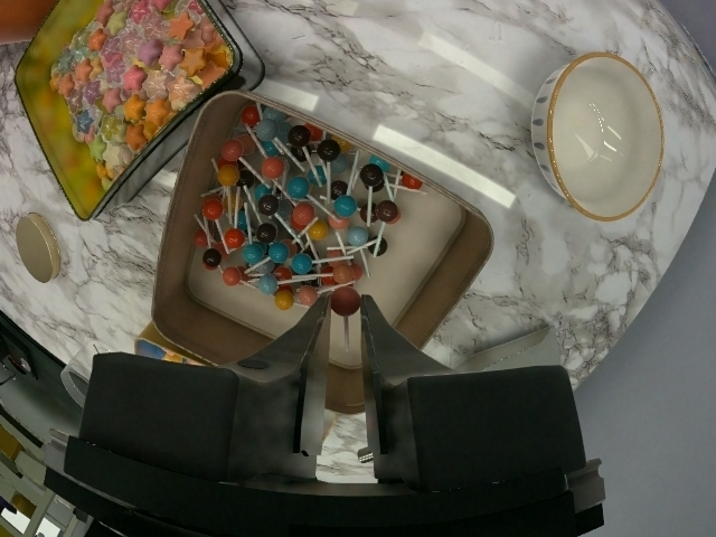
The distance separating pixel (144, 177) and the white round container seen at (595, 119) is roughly 35.1 cm.
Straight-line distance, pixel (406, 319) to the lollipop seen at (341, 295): 12.1 cm.
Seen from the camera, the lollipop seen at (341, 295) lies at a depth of 14.2 cm.
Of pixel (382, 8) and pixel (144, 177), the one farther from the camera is pixel (144, 177).
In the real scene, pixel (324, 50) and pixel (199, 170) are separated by 11.5 cm, point to point.
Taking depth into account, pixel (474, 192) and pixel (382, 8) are 14.7 cm apart.
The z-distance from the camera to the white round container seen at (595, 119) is 17.8 cm.
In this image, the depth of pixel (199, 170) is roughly 18.2 cm.
